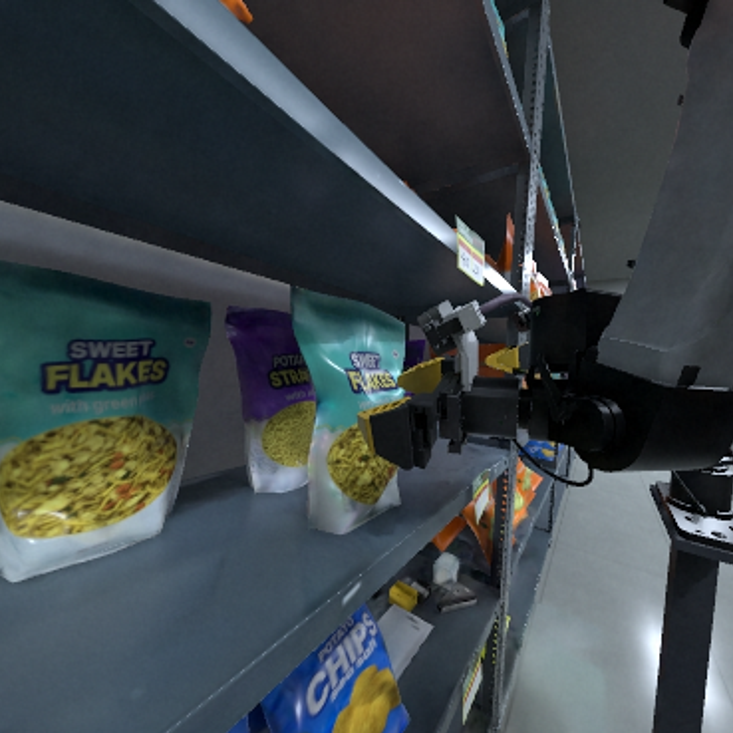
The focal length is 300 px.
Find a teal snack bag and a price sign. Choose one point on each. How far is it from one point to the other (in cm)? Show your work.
Teal snack bag: pixel (110, 398), depth ≈ 30.6 cm
Price sign: pixel (467, 247), depth ≈ 42.6 cm
Gap in the image plane ≈ 44.5 cm
Depth gap = 42.6 − 30.6 = 12.0 cm
Distance = √(gap in the image plane² + depth gap²) = √(44.5² + 12.0²) = 46.1 cm
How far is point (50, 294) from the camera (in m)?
0.293
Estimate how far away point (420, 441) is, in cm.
24.4
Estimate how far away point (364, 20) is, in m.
0.476
